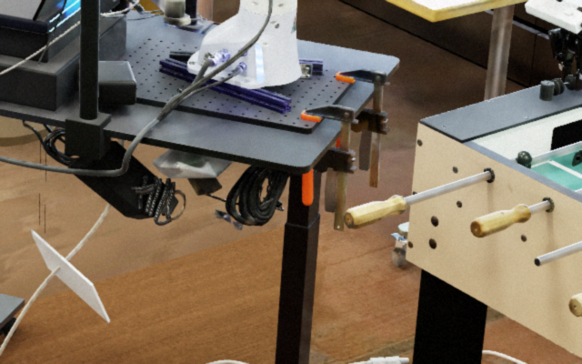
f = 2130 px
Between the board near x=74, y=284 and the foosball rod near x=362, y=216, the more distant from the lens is the board.
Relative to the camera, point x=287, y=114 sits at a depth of 4.05 m.
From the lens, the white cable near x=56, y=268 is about 4.31 m away.
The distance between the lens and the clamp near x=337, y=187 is 4.07 m.
